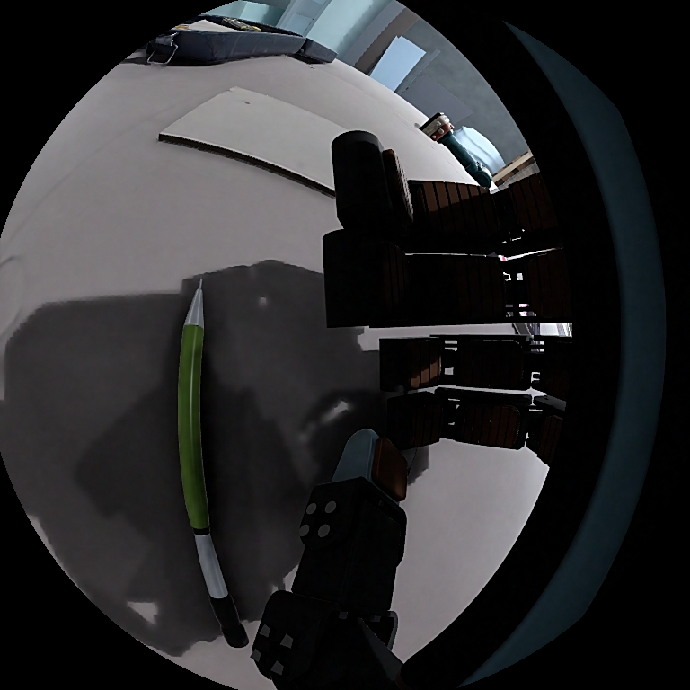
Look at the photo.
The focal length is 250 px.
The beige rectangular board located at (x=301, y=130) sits 0.131 metres from the camera.
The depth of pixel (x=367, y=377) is 0.108 metres.
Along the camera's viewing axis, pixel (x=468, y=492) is 0.125 metres out.
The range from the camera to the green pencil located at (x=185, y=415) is 0.061 metres.
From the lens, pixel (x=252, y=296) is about 0.091 metres away.
